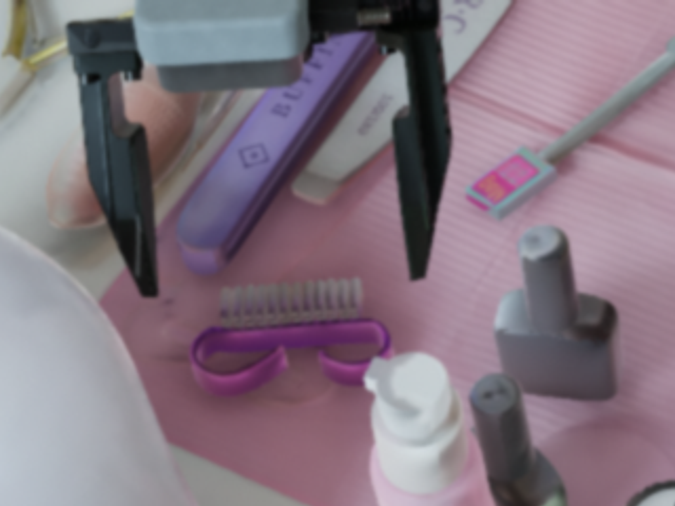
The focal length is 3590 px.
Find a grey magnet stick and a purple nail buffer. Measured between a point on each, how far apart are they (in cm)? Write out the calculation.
Grey magnet stick: at (519, 171), depth ≈ 118.6 cm
Purple nail buffer: at (264, 157), depth ≈ 119.2 cm
Gap in the image plane ≈ 8.5 cm
Depth gap = 119.2 − 118.6 = 0.6 cm
Distance = √(gap in the image plane² + depth gap²) = √(8.5² + 0.6²) = 8.5 cm
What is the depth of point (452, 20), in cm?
123.0
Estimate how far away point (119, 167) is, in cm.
109.9
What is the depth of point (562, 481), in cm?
108.2
